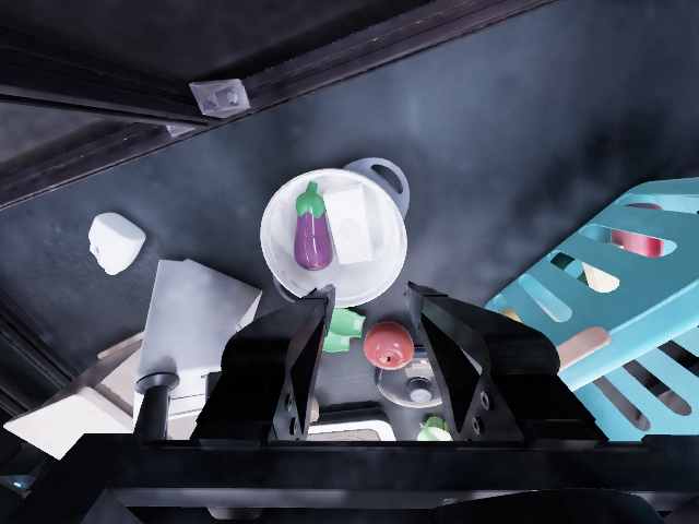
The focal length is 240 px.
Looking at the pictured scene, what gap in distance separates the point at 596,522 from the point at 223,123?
0.271m

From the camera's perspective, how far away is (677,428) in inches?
7.61

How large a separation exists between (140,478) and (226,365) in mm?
26

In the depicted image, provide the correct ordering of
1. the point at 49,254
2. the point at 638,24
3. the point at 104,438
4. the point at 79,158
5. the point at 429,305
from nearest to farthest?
1. the point at 104,438
2. the point at 429,305
3. the point at 638,24
4. the point at 79,158
5. the point at 49,254

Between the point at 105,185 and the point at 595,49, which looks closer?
the point at 595,49

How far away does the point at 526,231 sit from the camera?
0.227 meters

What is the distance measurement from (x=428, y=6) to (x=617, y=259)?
0.689ft

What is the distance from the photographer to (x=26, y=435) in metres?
0.265

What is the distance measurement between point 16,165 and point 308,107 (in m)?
0.306

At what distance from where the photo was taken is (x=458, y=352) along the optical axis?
0.355 ft

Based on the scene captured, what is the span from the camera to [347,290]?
0.228 meters

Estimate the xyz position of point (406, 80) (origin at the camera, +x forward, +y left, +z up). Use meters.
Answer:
(0.184, -0.044, 0.141)

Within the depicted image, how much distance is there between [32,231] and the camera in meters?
0.276

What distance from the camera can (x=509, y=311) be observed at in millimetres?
251

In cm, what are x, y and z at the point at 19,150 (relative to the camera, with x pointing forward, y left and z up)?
(19.5, 27.0, 9.2)

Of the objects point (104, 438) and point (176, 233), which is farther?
point (176, 233)

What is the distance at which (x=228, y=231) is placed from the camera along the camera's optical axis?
10.00 inches
